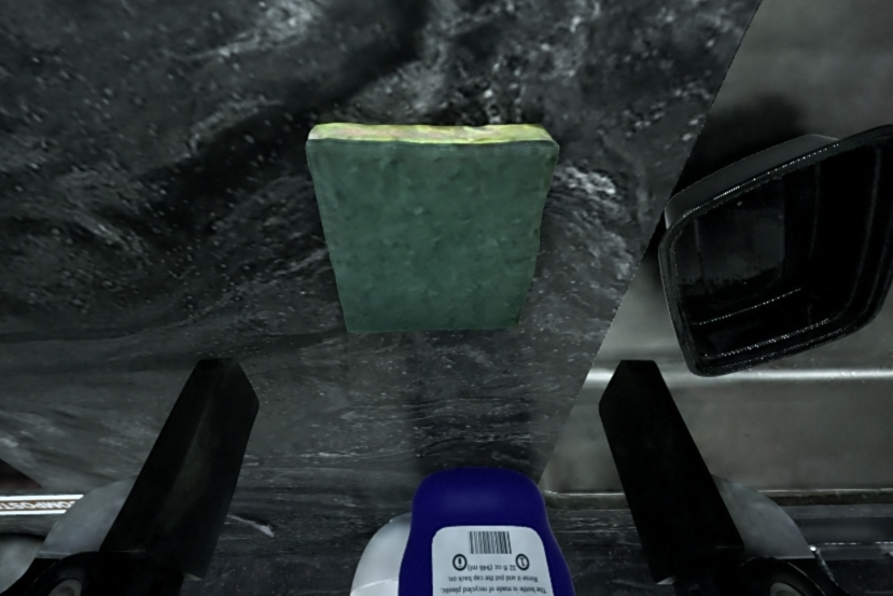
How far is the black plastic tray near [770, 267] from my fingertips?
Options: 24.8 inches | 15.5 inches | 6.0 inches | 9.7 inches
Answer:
15.5 inches
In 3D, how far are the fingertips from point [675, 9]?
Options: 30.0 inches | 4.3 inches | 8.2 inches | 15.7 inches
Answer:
4.3 inches
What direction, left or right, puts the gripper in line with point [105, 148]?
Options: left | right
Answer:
left
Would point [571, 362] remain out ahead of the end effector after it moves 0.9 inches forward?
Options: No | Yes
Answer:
Yes
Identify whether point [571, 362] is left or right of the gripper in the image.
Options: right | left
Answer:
right
